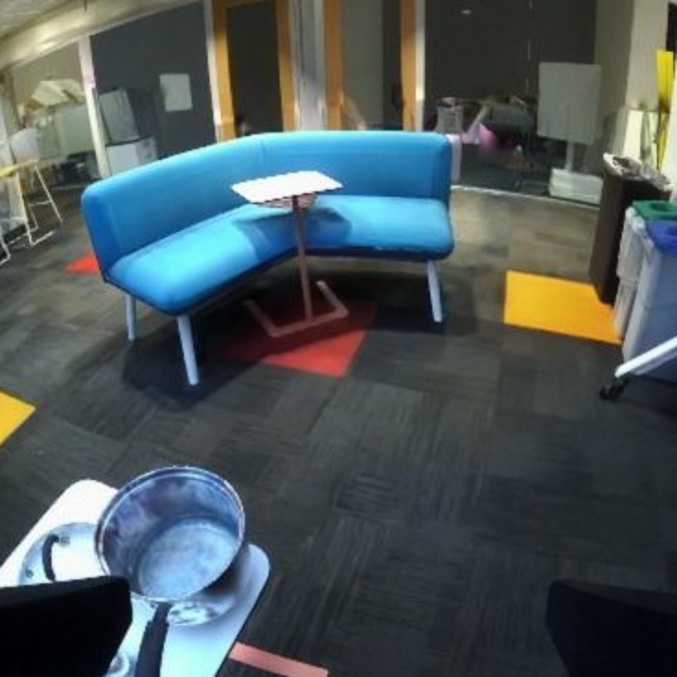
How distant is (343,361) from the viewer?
187.6cm

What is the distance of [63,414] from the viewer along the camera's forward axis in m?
1.65

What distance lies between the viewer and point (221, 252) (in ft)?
5.73

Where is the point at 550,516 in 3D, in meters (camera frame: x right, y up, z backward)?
(0.635, -0.523, -1.188)

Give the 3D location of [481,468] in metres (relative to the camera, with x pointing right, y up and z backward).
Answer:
(0.456, -0.411, -1.369)

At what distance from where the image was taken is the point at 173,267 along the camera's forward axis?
167.3 centimetres

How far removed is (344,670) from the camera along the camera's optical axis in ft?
2.83

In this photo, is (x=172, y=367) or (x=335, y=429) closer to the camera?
(x=335, y=429)

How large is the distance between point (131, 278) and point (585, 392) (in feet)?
6.16

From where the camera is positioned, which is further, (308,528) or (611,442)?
(611,442)

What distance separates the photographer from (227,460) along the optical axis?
1443mm

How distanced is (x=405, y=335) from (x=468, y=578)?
116.2cm

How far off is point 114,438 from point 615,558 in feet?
5.66

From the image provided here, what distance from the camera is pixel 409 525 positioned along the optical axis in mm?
1210

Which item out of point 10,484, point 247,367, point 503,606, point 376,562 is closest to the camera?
point 503,606

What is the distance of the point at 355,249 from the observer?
6.356ft

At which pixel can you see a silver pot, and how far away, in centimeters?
[206, 563], 49.3 centimeters

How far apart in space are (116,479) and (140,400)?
414 millimetres
